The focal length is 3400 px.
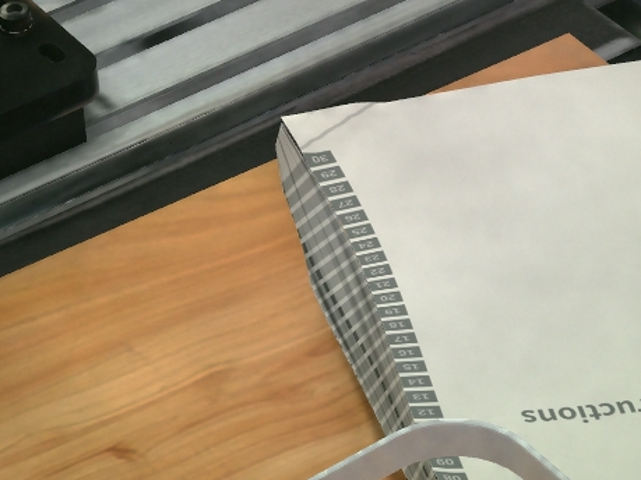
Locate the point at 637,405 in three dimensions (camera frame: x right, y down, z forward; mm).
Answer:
(86, 45, 925)

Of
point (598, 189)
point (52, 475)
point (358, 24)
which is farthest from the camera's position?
point (358, 24)

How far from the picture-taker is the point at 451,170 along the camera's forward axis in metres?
1.021

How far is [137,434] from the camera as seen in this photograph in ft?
3.115

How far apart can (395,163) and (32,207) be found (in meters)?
0.112

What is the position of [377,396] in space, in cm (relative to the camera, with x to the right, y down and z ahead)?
(1.6, 4.3, 93.8)

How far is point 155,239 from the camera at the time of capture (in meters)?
1.018

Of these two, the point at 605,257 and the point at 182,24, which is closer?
the point at 605,257

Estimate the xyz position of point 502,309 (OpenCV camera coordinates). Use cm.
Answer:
(5.1, 2.0, 96.2)

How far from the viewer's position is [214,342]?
979mm

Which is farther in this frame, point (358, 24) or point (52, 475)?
point (358, 24)

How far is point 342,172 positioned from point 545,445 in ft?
0.488

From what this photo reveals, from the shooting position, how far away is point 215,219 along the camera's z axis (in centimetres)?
102.4

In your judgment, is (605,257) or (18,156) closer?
(605,257)

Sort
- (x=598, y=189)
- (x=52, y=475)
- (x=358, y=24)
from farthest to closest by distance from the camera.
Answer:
1. (x=358, y=24)
2. (x=598, y=189)
3. (x=52, y=475)

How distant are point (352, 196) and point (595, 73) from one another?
0.305 ft

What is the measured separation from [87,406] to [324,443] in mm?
70

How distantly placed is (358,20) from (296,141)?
0.091 meters

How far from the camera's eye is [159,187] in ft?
3.466

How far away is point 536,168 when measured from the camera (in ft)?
3.339

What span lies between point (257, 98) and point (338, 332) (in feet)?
0.413

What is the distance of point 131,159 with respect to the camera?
1055 millimetres

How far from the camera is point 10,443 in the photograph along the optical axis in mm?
949
